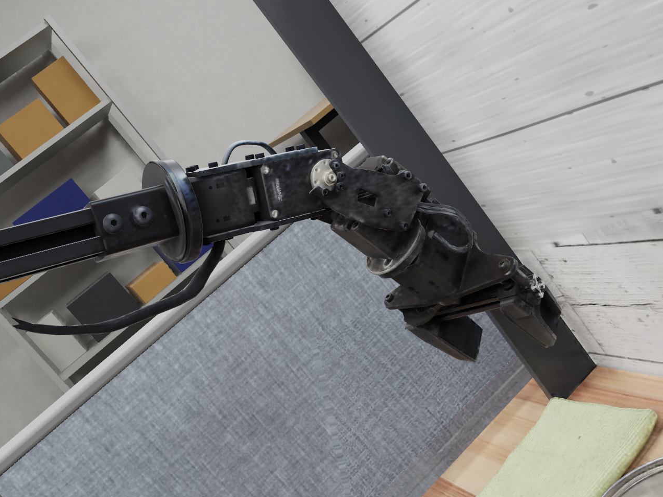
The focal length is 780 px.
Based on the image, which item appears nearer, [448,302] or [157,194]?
[157,194]

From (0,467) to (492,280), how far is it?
36.4 cm

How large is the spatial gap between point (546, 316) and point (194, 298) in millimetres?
266

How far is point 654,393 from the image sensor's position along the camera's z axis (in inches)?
20.87

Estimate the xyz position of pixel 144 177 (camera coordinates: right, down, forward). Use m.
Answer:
(-0.089, -0.034, 0.374)

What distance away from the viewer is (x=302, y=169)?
38.6 centimetres

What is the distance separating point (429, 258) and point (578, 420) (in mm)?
200

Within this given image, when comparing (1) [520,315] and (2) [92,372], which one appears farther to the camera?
(2) [92,372]

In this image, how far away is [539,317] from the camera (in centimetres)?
43.5

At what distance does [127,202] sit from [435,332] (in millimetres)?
217

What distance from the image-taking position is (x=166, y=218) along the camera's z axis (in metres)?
0.35

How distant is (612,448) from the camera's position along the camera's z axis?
0.49 meters

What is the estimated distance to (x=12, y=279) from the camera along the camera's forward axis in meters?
0.33

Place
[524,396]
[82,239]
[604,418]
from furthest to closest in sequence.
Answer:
1. [524,396]
2. [604,418]
3. [82,239]

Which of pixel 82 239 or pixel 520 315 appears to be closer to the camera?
pixel 82 239

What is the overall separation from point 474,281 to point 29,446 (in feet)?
1.10

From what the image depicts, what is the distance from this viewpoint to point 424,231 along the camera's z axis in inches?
16.88

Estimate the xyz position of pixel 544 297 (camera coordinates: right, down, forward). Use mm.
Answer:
(123, 28, 452)

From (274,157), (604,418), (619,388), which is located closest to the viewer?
(274,157)

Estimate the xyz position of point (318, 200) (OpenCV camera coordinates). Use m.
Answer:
(-0.006, -0.024, 0.391)

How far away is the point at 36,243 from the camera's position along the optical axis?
1.090ft

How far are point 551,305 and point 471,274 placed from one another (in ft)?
0.18

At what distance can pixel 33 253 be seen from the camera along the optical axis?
0.33m
